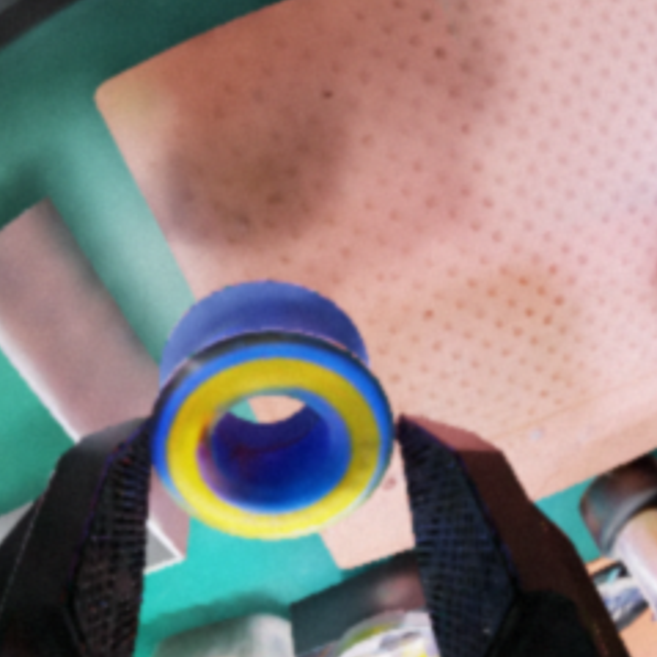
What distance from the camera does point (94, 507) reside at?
0.059 metres

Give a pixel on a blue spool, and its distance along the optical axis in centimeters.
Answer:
(221, 358), 8.7 centimeters

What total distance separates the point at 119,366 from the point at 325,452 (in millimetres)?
69

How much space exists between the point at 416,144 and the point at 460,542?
10.8 cm

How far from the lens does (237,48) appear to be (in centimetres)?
12.8

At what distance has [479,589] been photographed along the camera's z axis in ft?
0.196

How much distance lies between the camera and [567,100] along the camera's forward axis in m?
0.143

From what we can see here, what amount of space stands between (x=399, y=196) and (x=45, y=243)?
0.306 feet

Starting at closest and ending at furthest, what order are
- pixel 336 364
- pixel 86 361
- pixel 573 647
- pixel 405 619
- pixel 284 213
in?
pixel 573 647
pixel 336 364
pixel 86 361
pixel 284 213
pixel 405 619

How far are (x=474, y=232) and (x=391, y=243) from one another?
2.4cm

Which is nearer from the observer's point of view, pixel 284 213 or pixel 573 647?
pixel 573 647

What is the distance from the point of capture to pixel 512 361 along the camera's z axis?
0.175 meters

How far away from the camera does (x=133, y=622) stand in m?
0.069

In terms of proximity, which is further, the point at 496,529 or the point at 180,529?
the point at 180,529

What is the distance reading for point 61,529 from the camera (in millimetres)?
54

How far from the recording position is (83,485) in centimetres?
6.1

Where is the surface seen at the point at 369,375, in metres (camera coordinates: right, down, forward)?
(0.007, 0.008, 0.091)

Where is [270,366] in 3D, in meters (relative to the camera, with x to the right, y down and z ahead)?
(-0.009, 0.006, 0.089)
